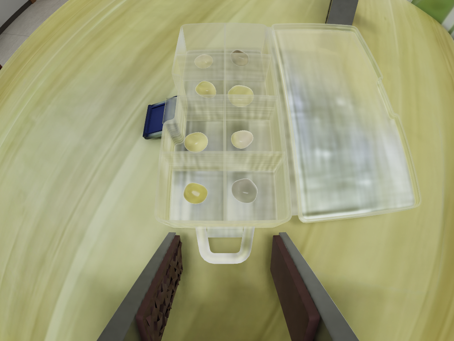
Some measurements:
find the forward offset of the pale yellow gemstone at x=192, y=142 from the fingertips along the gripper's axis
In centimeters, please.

3.8cm

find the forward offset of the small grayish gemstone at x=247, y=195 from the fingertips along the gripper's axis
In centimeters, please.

2.2cm

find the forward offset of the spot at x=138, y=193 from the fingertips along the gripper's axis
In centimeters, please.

3.3cm

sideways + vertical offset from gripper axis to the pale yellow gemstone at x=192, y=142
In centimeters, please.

left by 2.0cm, up by 5.0cm

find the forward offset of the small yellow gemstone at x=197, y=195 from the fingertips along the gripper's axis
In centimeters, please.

2.3cm

